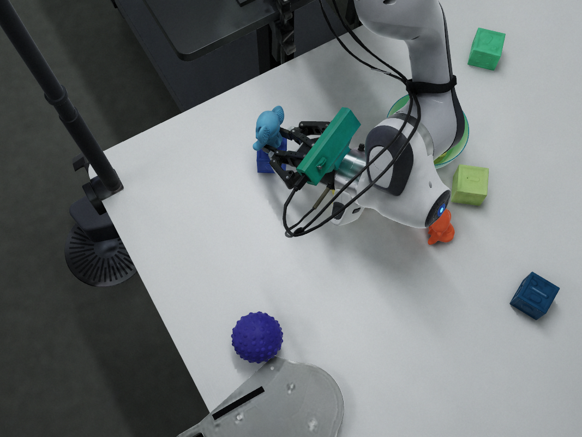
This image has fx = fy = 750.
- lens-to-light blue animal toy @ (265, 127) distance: 1.27 m
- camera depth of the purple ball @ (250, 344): 1.22 m
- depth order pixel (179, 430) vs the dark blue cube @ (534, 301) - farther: pixel (179, 430)
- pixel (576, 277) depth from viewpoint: 1.35 m
